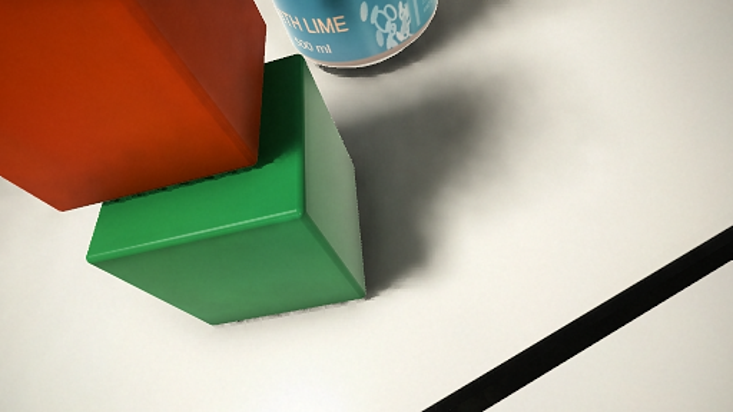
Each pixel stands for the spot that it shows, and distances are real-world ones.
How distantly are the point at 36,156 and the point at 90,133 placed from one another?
14 mm

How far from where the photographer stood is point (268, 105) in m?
0.099

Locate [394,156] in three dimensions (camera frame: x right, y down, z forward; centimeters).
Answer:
(1.0, -1.7, 14.6)

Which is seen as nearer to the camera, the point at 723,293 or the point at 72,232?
the point at 723,293

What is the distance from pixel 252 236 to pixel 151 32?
41 millimetres

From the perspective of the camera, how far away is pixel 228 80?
3.25 inches

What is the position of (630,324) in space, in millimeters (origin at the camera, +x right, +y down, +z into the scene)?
(64, 28, 101)

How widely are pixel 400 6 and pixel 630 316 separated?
2.681 feet

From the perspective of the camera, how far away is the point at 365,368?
112mm

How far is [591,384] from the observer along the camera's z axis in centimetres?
9.7

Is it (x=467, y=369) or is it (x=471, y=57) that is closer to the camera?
(x=467, y=369)

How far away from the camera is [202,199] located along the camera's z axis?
0.089 m

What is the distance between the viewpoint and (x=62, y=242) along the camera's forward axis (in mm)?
166

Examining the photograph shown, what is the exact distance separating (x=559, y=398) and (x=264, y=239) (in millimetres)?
76

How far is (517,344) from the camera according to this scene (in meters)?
0.105

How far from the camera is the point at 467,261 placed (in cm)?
12.0

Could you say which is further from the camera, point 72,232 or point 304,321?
point 72,232
